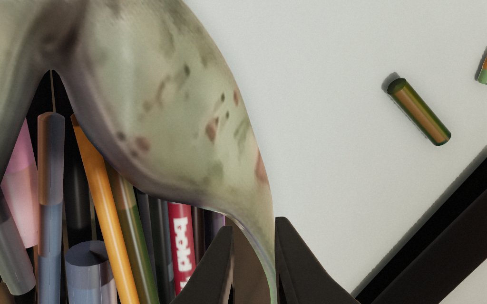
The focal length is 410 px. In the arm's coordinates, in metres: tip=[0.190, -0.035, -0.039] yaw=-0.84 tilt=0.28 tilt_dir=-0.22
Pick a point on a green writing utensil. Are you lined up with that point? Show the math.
Green writing utensil: at (138, 260)
Spot straight below the gripper: (225, 170)
Gap right in the image ≈ -0.037 m
Gap up in the image ≈ -0.038 m
Image right, in the arm's axes = (cos(yaw), sin(yaw)) = (cos(-0.84), sin(-0.84)) = (0.667, -0.745)
Image up, in the arm's axes = (-sin(yaw), cos(yaw)) = (0.745, 0.667)
Move = gap right · image right + gap up · image up = -0.037 · (0.667, -0.745) + (-0.038) · (0.745, 0.667) = (-0.053, 0.002) m
Goal = tip + move = (0.190, -0.035) + (-0.053, 0.002) = (0.137, -0.033) m
Distance to move = √((-0.053)² + 0.002²) = 0.053 m
Lined up (within 0.02 m)? 0.053 ≥ 0.02, so no
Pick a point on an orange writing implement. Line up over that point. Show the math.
Orange writing implement: at (112, 225)
Spot straight below the gripper: (225, 170)
Gap right in the image ≈ -0.044 m
Gap up in the image ≈ -0.021 m
Image right, in the arm's axes = (cos(yaw), sin(yaw)) = (cos(-0.84), sin(-0.84)) = (0.667, -0.745)
Image up, in the arm's axes = (-sin(yaw), cos(yaw)) = (0.745, 0.667)
Move = gap right · image right + gap up · image up = -0.044 · (0.667, -0.745) + (-0.021) · (0.745, 0.667) = (-0.045, 0.019) m
Goal = tip + move = (0.190, -0.035) + (-0.045, 0.019) = (0.145, -0.016) m
Distance to move = √((-0.045)² + 0.019²) = 0.049 m
Lined up before moving (within 0.02 m)? 0.049 ≥ 0.02, so no
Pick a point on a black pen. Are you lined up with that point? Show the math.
Black pen: at (161, 264)
Spot straight below the gripper: (225, 170)
Gap right in the image ≈ -0.028 m
Gap up in the image ≈ -0.045 m
Image right, in the arm's axes = (cos(yaw), sin(yaw)) = (cos(-0.84), sin(-0.84)) = (0.667, -0.745)
Image up, in the arm's axes = (-sin(yaw), cos(yaw)) = (0.745, 0.667)
Move = gap right · image right + gap up · image up = -0.028 · (0.667, -0.745) + (-0.045) · (0.745, 0.667) = (-0.052, -0.009) m
Goal = tip + move = (0.190, -0.035) + (-0.052, -0.009) = (0.138, -0.044) m
Distance to move = √((-0.052)² + (-0.009)²) = 0.053 m
Lined up (within 0.02 m)? 0.053 ≥ 0.02, so no
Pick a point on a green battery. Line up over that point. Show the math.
Green battery: at (415, 113)
Spot straight below the gripper: (225, 170)
Gap right in the image ≈ 0.100 m
Gap up in the image ≈ 0.002 m
Image right, in the arm's axes = (cos(yaw), sin(yaw)) = (cos(-0.84), sin(-0.84)) = (0.667, -0.745)
Image up, in the arm's axes = (-sin(yaw), cos(yaw)) = (0.745, 0.667)
Move = gap right · image right + gap up · image up = 0.100 · (0.667, -0.745) + 0.002 · (0.745, 0.667) = (0.068, -0.073) m
Goal = tip + move = (0.190, -0.035) + (0.068, -0.073) = (0.258, -0.108) m
Distance to move = √(0.068² + (-0.073)²) = 0.100 m
Lined up before moving (within 0.02 m)? 0.100 ≥ 0.02, so no
